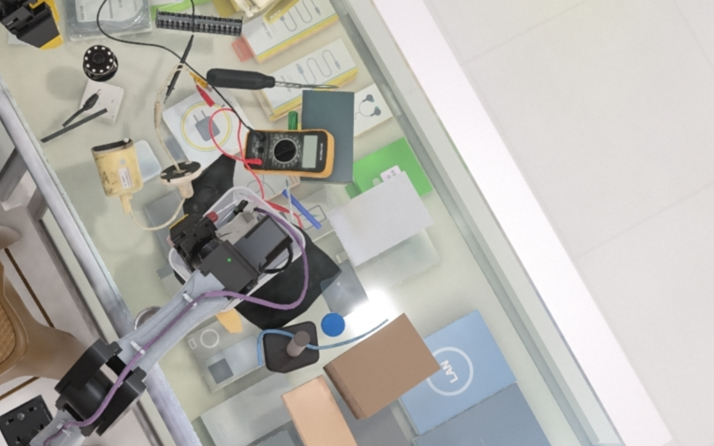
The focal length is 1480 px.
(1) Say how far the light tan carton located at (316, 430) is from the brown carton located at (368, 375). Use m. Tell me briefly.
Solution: About 0.16 m apart.
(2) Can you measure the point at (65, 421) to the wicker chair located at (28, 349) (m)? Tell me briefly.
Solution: 0.73 m
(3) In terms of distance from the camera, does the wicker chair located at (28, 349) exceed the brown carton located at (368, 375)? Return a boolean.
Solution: true
